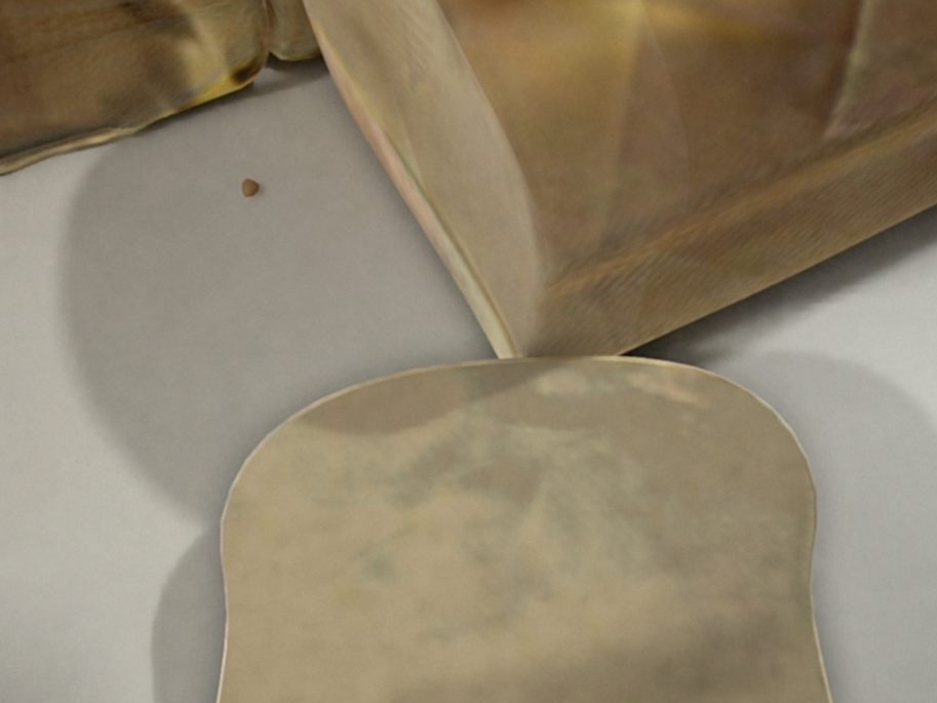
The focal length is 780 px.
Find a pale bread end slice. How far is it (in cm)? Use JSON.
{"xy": [500, 581], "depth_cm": 12.7}
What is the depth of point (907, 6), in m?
0.102
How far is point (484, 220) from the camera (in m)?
0.137
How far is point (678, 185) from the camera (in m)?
0.108
